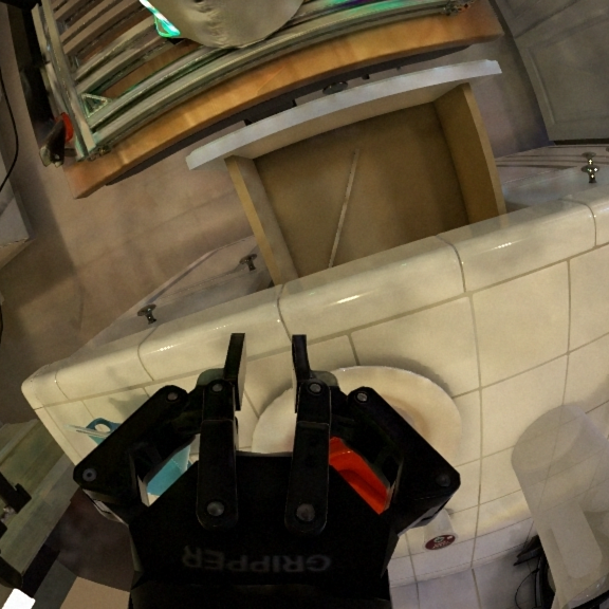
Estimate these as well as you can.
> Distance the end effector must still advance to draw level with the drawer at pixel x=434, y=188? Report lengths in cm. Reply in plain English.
Only counting the approach direction, the drawer at pixel x=434, y=188 is forward of the fingertip plane by 27.4 centimeters.
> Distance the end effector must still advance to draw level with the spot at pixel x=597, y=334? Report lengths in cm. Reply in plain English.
Only counting the approach direction, the spot at pixel x=597, y=334 is forward of the fingertip plane by 4.8 centimeters.
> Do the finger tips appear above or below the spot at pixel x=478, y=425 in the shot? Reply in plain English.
In the shot, the finger tips are above the spot at pixel x=478, y=425.
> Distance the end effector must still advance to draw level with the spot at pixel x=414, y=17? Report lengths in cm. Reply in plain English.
Only counting the approach direction, the spot at pixel x=414, y=17 is forward of the fingertip plane by 23.9 centimeters.
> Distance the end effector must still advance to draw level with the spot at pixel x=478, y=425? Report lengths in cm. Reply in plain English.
Only counting the approach direction, the spot at pixel x=478, y=425 is forward of the fingertip plane by 5.0 centimeters.
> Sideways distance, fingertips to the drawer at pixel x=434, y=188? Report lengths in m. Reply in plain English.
The lateral move that lines the hand up with the drawer at pixel x=434, y=188 is 0.214 meters right.
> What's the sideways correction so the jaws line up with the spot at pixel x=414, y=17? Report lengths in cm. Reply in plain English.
The lateral shift required before the jaws line up with the spot at pixel x=414, y=17 is 16.0 centimeters right.
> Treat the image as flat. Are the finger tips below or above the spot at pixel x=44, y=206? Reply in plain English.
The finger tips appear below the spot at pixel x=44, y=206 in the image.
